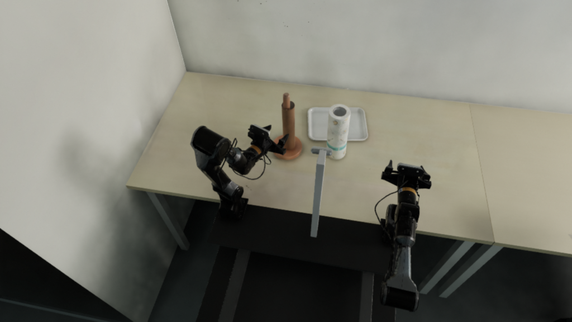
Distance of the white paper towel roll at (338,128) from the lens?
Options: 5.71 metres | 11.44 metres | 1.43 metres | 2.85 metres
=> 1.43 metres
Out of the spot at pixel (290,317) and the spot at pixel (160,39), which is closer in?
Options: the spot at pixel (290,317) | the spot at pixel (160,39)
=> the spot at pixel (290,317)
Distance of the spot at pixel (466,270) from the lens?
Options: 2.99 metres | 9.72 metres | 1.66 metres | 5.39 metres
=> 1.66 metres
